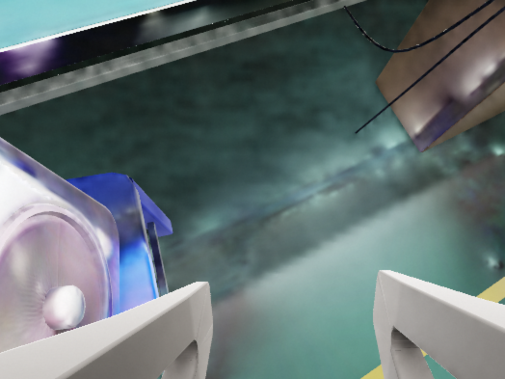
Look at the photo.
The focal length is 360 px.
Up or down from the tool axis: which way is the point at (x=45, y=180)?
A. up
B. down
B
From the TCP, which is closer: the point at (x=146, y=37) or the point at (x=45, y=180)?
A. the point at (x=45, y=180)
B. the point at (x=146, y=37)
B
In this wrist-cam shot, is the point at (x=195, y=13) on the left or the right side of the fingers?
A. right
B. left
B
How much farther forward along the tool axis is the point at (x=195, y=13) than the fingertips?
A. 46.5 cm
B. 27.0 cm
B
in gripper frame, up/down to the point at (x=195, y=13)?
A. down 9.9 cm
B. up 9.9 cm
B
